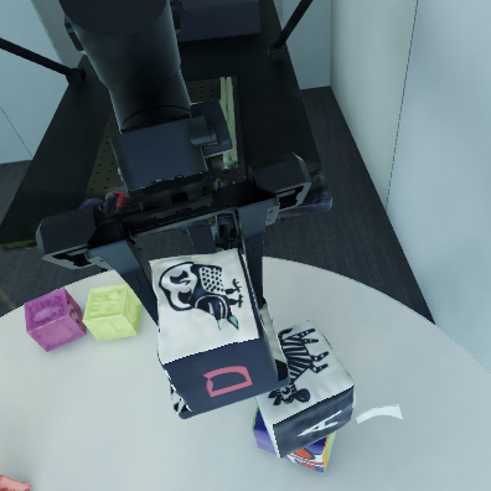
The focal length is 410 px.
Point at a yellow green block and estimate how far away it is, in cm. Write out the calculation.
Location: (122, 314)
Endpoints: (83, 316), (141, 307)
Span in the image = √((141 - 83)² + (316 - 307)²) = 59 px
Actual span ≈ 8.2 cm
Depth = focal length · actual span / span in the image = 410 · 8.2 / 59 = 57.0 cm
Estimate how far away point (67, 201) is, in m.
0.79
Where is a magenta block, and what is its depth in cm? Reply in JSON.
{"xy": [60, 318], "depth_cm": 53.9}
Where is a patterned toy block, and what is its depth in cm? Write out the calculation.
Location: (200, 296)
Endpoints: (188, 255), (235, 402)
Span in the image = √((235 - 188)² + (402 - 255)²) = 154 px
Actual span ≈ 10.5 cm
Depth = focal length · actual span / span in the image = 410 · 10.5 / 154 = 28.0 cm
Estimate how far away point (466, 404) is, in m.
0.48
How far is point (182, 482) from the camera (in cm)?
44.9
